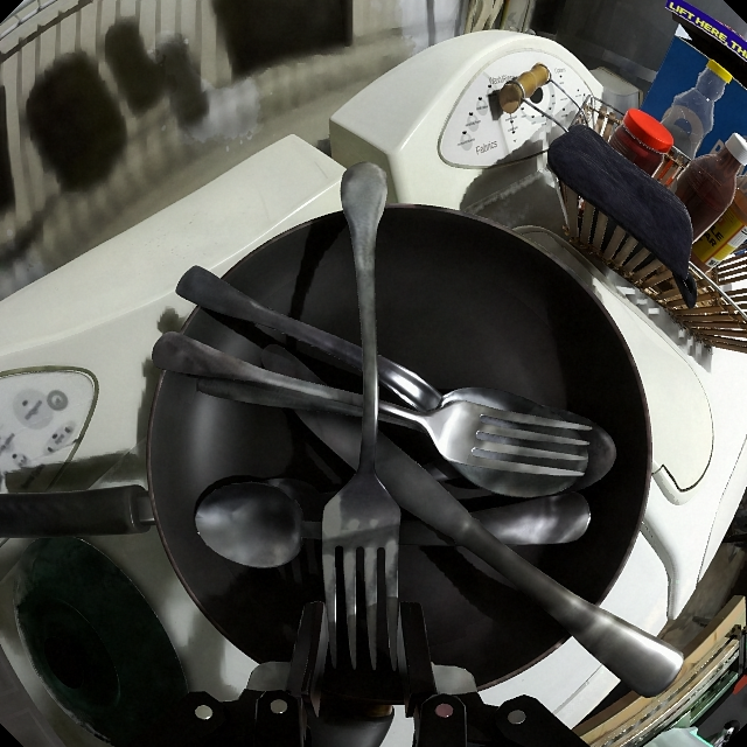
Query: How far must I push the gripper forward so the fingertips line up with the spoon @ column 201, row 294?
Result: about 5.9 cm
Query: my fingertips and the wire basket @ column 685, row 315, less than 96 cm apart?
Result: yes
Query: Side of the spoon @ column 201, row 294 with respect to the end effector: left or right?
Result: left
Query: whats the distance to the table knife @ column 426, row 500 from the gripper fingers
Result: about 5.0 cm
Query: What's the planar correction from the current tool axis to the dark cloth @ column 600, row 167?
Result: 20.3 cm to the right; 23.6 cm up
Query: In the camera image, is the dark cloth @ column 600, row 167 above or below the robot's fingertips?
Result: above
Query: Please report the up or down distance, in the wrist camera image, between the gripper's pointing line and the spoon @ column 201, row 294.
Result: 11.2 cm up
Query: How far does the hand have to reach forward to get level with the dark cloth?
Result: about 17.7 cm
